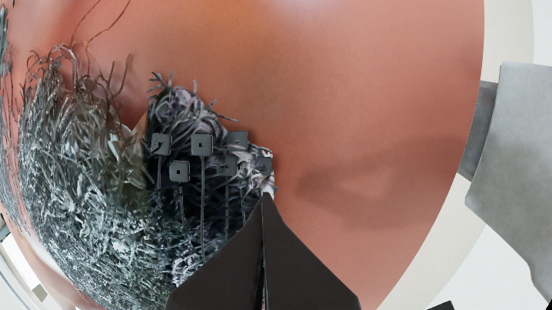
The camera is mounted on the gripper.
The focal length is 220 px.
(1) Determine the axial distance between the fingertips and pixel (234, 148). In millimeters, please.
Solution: Approx. 17mm.
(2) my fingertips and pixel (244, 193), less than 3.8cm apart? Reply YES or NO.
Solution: YES
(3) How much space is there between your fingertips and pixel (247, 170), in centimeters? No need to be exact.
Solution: 2cm, roughly.
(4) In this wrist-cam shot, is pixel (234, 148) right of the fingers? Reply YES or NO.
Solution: NO
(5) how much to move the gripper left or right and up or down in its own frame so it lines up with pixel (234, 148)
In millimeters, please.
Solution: It's 16mm to the left and 23mm up in the gripper's frame.
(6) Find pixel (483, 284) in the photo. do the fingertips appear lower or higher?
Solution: In the photo, the fingertips appear higher than pixel (483, 284).
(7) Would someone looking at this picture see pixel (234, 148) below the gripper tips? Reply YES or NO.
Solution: NO.
